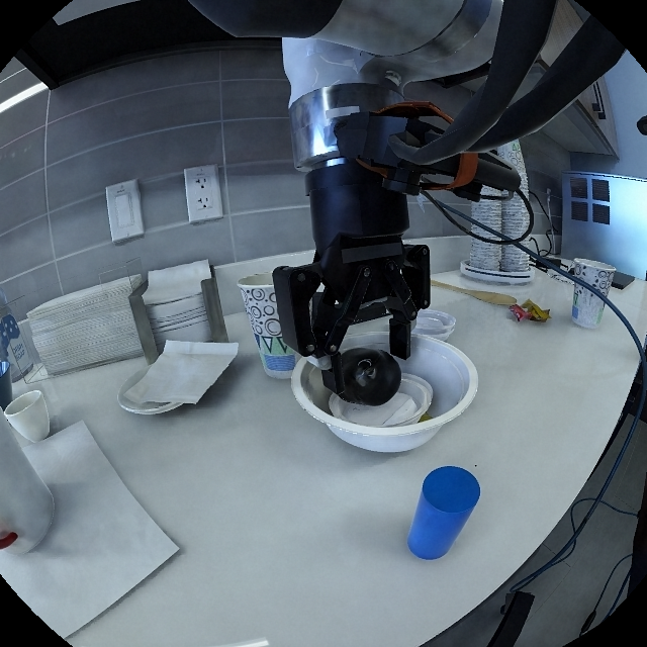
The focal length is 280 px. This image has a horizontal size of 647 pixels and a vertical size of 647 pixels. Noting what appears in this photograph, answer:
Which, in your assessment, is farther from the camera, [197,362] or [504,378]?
[197,362]

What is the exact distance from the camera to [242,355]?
1.284 ft

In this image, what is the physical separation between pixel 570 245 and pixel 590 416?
1.269 m

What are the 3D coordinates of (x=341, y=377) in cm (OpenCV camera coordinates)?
(1.3, 4.1, 21.2)

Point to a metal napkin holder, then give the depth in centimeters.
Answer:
(136,310), 34.7 centimeters

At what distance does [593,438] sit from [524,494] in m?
0.108

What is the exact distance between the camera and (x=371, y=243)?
19.7 cm

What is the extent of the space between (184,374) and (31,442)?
0.244m

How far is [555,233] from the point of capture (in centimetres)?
108.2

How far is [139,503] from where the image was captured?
0.154 meters

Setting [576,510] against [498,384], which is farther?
[576,510]

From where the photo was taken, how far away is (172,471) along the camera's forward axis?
7.59 inches

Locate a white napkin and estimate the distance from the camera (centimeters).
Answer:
(174, 376), 31.5 centimeters

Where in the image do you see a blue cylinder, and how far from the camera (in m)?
[445,507], 0.098 m

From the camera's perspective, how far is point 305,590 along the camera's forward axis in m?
0.107

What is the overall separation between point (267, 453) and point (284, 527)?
0.074 meters

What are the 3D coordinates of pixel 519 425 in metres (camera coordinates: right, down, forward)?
(0.179, 0.093, 0.204)

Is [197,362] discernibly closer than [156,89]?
Yes

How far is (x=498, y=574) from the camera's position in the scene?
0.093m

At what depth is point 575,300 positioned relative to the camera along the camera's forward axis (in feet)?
1.184
